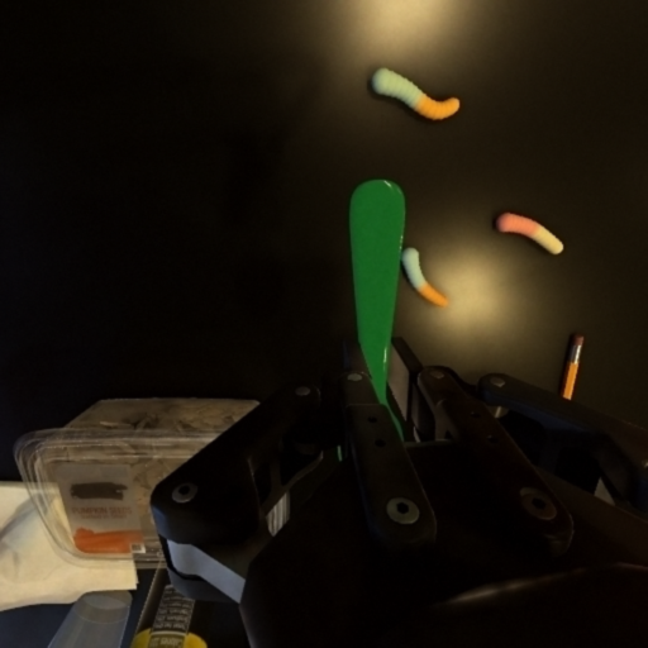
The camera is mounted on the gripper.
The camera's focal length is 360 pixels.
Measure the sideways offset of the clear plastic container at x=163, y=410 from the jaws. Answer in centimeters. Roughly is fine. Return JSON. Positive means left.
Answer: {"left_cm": 14}
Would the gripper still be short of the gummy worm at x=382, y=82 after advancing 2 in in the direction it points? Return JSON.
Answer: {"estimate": true}
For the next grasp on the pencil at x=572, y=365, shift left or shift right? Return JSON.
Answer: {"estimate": "right"}
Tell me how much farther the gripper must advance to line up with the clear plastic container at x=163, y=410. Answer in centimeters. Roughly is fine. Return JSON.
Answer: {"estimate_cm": 9}
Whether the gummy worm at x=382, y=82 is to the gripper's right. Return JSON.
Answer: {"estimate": true}
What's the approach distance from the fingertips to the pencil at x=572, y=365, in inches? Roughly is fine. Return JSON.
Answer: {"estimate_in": 4}
